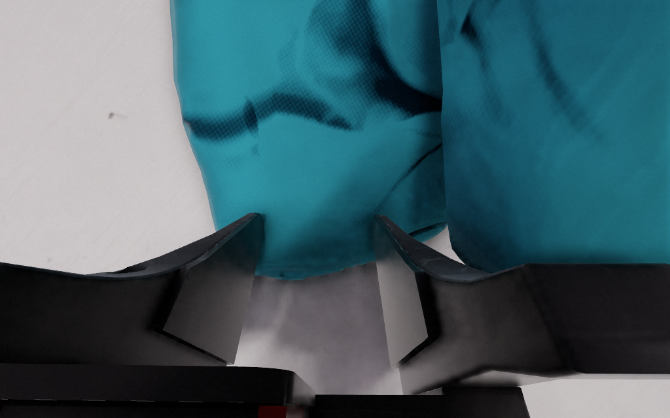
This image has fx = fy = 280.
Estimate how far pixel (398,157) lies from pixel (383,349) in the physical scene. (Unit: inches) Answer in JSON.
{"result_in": 4.4}
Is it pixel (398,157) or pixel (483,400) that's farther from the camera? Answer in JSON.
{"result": "pixel (398,157)"}
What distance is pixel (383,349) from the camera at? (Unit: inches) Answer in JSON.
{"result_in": 6.5}
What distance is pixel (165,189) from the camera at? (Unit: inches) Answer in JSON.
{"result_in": 6.4}
